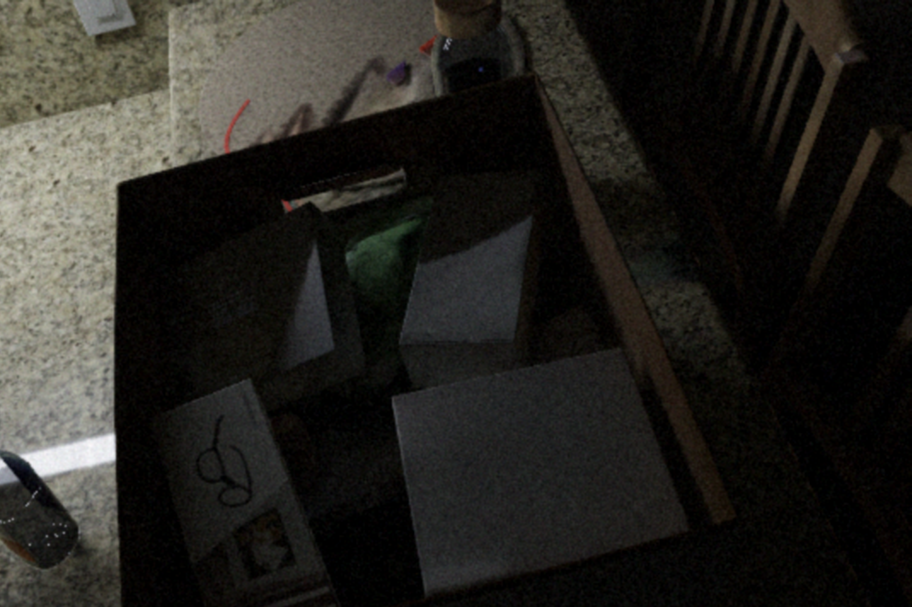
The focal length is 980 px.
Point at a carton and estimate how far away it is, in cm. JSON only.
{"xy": [270, 309], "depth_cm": 69.6}
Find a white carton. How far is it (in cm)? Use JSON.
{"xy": [466, 232], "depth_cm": 69.4}
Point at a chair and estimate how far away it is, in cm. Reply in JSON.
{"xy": [836, 28], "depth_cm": 95.5}
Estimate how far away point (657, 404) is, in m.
0.583
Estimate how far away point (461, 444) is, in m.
0.571
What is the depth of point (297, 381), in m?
0.689
